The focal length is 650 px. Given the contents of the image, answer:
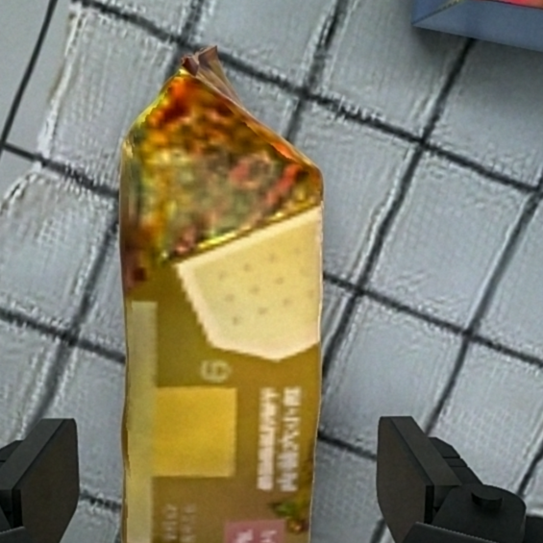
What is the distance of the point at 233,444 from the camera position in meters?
0.148

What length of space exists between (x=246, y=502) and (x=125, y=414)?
0.036 m

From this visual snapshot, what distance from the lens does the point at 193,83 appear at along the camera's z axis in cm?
14.0

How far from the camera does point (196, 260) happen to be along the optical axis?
141 millimetres

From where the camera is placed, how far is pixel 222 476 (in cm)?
15.0

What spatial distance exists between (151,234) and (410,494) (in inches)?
2.92

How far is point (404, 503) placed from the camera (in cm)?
12.7

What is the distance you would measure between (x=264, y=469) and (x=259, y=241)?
2.11 inches

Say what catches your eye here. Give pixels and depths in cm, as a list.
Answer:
- yellow gold biscuit pack (218, 180): 14.0 cm

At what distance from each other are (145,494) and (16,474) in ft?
0.132

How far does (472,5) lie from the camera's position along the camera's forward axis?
0.490 ft

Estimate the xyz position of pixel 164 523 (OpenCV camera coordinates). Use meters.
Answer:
(-0.025, 0.059, 0.150)

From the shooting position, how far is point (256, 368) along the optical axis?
0.480 feet

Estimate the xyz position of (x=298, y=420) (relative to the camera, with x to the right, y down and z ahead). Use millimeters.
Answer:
(6, 35, 150)

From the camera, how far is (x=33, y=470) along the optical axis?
116mm
